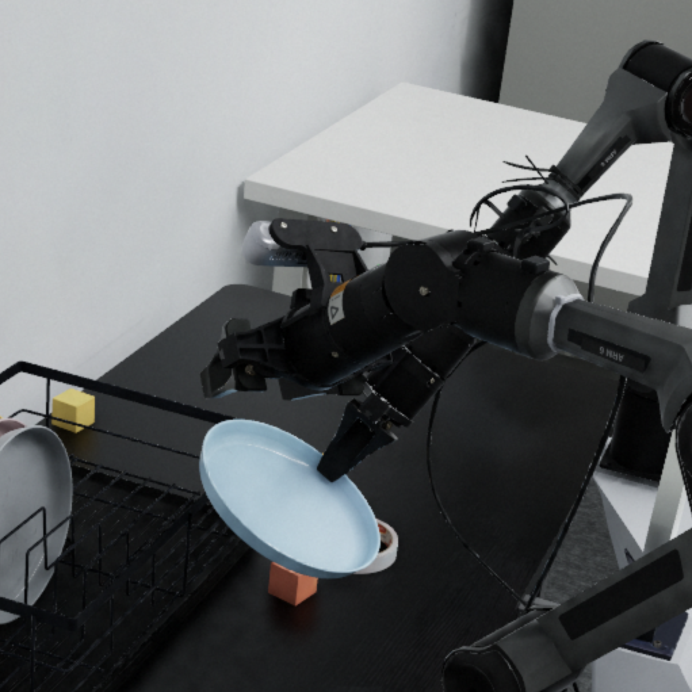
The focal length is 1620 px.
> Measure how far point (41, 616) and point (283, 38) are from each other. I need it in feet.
4.6
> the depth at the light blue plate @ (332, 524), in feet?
4.8
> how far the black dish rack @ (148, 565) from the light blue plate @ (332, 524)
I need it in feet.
0.8
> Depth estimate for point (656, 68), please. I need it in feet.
4.9
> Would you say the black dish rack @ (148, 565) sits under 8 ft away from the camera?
Yep
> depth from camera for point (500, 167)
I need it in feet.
8.8
